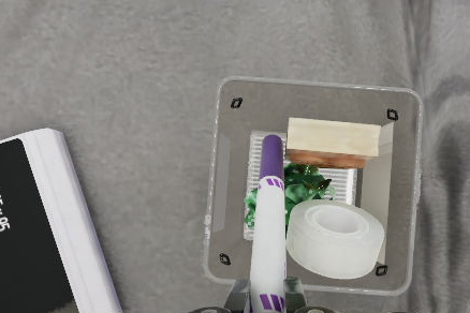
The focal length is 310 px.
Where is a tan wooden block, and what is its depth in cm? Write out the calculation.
Location: (332, 153)
Edges: (286, 141), (377, 149)
Size in pixels = √((377 - 286)² + (149 - 141)²) = 91 px
Physical size ≈ 5.1 cm
Depth = focal length · physical size / size in pixels = 310 · 5.1 / 91 = 17.4 cm
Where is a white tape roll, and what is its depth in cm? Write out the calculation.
Location: (352, 244)
Edges: (288, 224), (378, 254)
Size in pixels = √((378 - 288)² + (254 - 224)²) = 95 px
Physical size ≈ 4.9 cm
Depth = focal length · physical size / size in pixels = 310 · 4.9 / 95 = 16.0 cm
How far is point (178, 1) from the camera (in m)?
0.23
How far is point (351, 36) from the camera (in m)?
0.23
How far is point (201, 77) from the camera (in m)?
0.23
